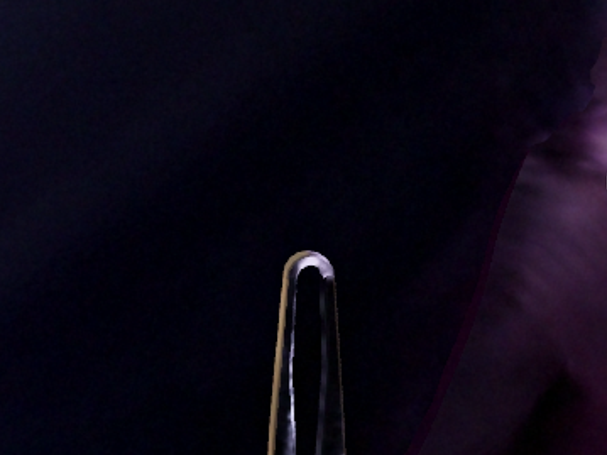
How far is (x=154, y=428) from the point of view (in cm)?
13.8

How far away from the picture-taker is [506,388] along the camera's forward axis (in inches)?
5.06

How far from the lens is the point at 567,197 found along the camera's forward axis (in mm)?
121

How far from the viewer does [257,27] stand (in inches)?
4.67

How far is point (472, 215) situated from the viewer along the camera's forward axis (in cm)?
13.7

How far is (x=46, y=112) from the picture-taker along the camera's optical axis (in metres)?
0.122

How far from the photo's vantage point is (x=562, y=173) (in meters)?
0.122

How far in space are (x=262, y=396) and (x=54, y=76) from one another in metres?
0.100

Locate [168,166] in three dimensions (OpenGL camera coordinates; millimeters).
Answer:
(-32, 14, -124)

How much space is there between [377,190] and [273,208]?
0.086 feet

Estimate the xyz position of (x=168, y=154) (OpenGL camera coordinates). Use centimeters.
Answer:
(-3.2, 1.7, -12.3)

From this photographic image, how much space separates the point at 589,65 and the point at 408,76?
0.052 m

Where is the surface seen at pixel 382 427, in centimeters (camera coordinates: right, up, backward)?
(2.3, -5.8, -14.7)

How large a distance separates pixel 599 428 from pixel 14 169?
17.3 cm

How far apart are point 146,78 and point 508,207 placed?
0.095 m

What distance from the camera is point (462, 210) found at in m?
0.137

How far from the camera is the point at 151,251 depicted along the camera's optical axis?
0.435 feet

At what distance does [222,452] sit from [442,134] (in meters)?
0.106
